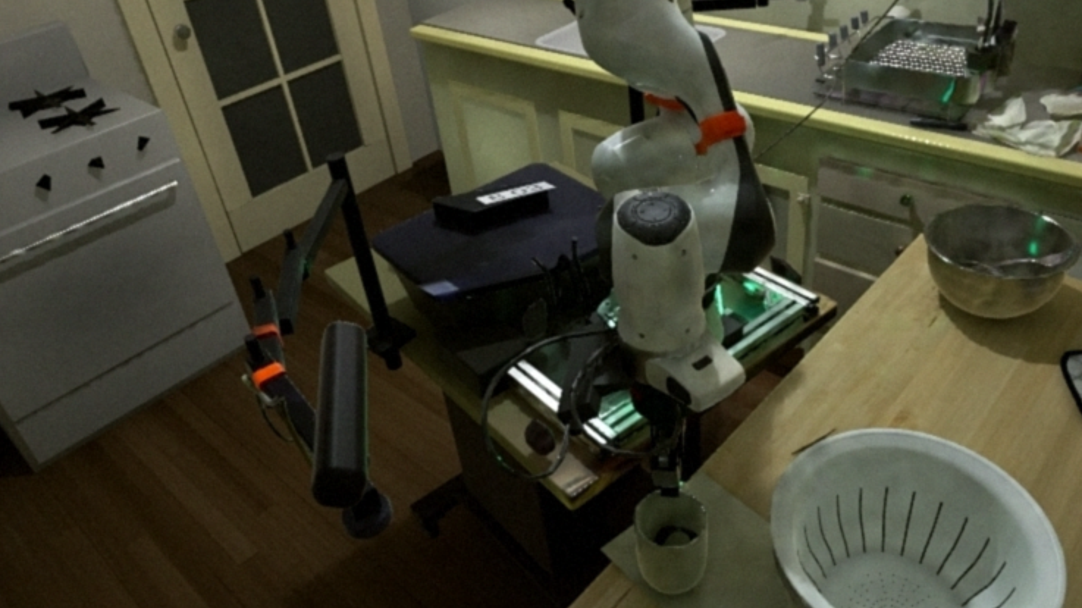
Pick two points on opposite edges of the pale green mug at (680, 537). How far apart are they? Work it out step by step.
Physical size: about 7.9 cm
Endpoints: (635, 542), (707, 535)
Size in the image = sqrt((707 - 635)^2 + (542 - 535)^2) = 72 px
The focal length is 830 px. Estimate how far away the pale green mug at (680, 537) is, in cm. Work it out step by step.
Distance = focal length * physical size / size in the image = 830 * 7.9 / 72 = 91.1 cm
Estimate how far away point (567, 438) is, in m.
0.79
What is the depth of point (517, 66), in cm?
269.9
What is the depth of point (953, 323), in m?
1.30
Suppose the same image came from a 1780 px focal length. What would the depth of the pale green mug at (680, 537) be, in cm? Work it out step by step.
Distance = focal length * physical size / size in the image = 1780 * 7.9 / 72 = 195.3 cm
